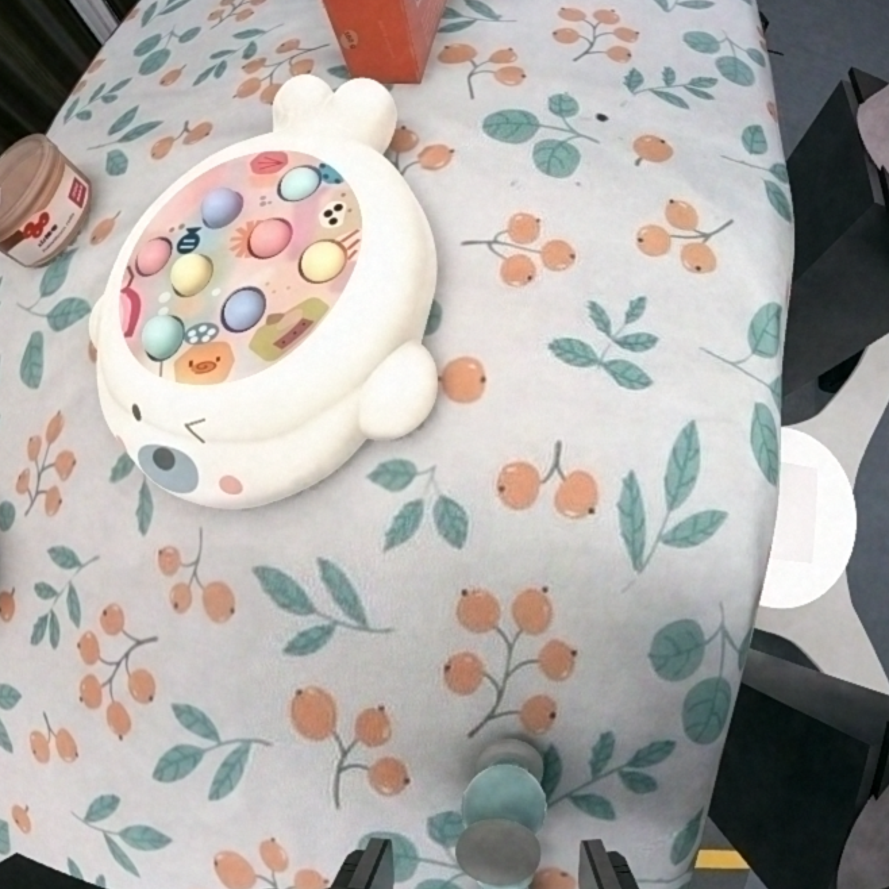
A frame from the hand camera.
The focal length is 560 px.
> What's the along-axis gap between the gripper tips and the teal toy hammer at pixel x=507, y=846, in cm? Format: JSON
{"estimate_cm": 1.5}
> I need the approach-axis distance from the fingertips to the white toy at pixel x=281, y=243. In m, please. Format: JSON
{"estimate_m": 0.044}
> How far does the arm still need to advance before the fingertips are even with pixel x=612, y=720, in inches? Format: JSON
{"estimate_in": 3.5}
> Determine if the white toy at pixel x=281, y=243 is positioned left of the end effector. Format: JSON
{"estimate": true}
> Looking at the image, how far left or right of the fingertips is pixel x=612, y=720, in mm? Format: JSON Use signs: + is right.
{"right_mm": 62}
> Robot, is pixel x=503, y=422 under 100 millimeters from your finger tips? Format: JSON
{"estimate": false}
